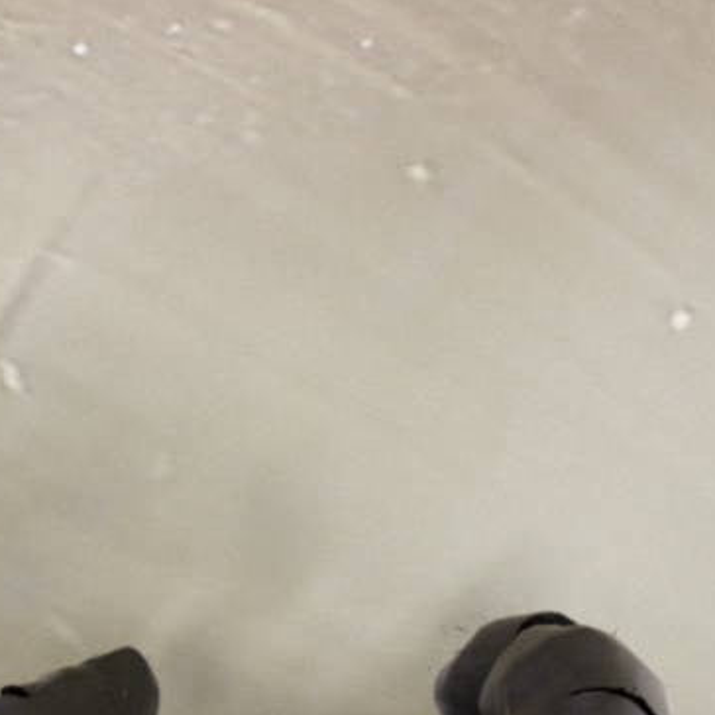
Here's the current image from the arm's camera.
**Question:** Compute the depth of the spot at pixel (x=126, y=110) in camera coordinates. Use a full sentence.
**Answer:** In this image, the depth of the spot at pixel (x=126, y=110) is roughly 15.5 cm.

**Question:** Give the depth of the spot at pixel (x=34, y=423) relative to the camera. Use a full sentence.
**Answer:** The picture puts the spot at pixel (x=34, y=423) at a depth of 15.2 cm.

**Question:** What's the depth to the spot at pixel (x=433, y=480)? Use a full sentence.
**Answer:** The spot at pixel (x=433, y=480) sits 16.8 cm from the camera.

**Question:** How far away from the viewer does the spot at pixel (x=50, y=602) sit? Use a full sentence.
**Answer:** Looking through the camera, the spot at pixel (x=50, y=602) is about 15.4 cm away.

